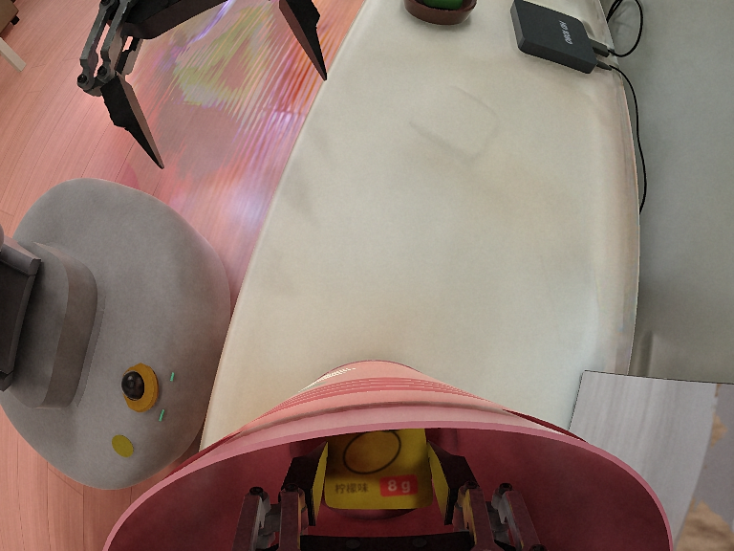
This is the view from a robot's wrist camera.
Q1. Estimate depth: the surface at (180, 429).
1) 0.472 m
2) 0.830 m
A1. 1

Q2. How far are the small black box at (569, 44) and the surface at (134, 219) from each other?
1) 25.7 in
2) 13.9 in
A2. 1

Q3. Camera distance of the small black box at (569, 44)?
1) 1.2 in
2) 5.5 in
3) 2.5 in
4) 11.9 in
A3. 4

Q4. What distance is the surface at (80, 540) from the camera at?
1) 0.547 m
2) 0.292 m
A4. 1

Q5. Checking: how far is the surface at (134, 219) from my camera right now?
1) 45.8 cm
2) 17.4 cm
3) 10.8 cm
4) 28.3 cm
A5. 1

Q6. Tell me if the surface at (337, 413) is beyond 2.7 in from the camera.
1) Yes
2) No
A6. 2

